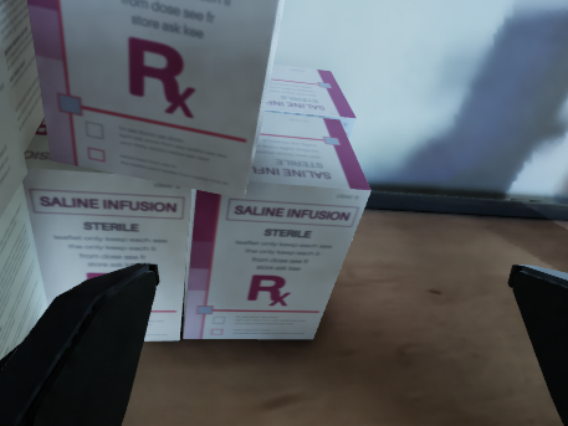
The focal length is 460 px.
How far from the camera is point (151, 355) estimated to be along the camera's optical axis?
0.242 m

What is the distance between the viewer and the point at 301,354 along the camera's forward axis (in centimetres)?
26.1

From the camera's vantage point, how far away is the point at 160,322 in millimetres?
238

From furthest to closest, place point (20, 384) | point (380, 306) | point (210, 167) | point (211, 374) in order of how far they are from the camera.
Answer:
1. point (380, 306)
2. point (211, 374)
3. point (210, 167)
4. point (20, 384)

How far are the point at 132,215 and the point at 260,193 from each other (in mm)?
54

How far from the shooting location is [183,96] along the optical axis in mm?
151

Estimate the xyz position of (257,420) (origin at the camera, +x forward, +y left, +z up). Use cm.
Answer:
(22.8, 1.3, -10.2)

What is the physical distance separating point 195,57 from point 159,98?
2.0 centimetres

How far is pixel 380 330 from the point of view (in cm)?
28.4

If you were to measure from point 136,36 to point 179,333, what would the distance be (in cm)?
16.1

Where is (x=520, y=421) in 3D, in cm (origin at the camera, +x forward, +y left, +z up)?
(25.6, -13.0, -11.5)

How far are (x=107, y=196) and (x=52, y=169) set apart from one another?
22 mm

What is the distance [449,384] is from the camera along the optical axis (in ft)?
0.869

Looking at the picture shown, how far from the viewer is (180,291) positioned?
22.4cm

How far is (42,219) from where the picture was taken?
0.601 ft

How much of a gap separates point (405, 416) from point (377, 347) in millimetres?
42

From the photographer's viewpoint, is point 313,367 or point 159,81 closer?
point 159,81

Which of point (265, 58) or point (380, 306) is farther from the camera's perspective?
point (380, 306)

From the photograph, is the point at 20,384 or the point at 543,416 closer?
the point at 20,384

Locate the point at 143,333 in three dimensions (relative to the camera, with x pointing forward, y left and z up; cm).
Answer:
(9.9, 3.0, -2.6)

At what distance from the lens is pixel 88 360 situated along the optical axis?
73mm

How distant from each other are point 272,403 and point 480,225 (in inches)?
9.75

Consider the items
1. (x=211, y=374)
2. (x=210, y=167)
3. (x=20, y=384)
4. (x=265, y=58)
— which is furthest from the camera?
(x=211, y=374)
